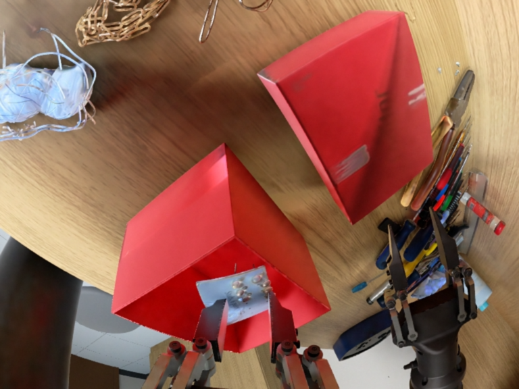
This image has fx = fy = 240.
**Question:** Where's the long navy handled screwdriver seen at (401,235) relative to the claw, left or right?
**Answer:** right

**Question:** How far must the end effector move forward until its tips are level with the long navy handled screwdriver seen at (401,235)? Measure in inches. Digits only.
**Answer:** 3.9

